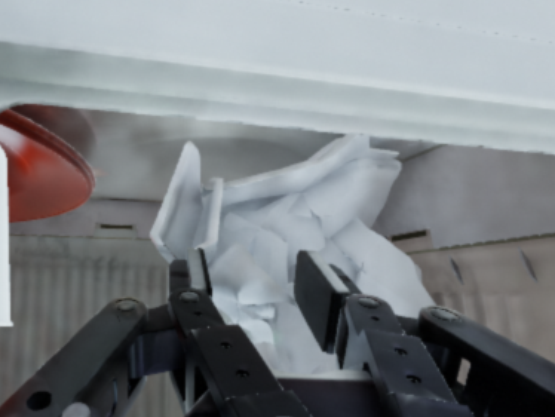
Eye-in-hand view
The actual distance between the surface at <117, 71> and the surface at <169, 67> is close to 0.9 centimetres.
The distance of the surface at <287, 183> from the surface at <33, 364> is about 24.2 centimetres.
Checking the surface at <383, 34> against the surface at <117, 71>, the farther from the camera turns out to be the surface at <383, 34>.
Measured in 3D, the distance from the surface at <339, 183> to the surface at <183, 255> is 9.7 centimetres.
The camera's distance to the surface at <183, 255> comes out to 17.1 centimetres.
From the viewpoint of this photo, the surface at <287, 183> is 20.6 centimetres away.
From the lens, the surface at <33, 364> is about 28.2 centimetres away.
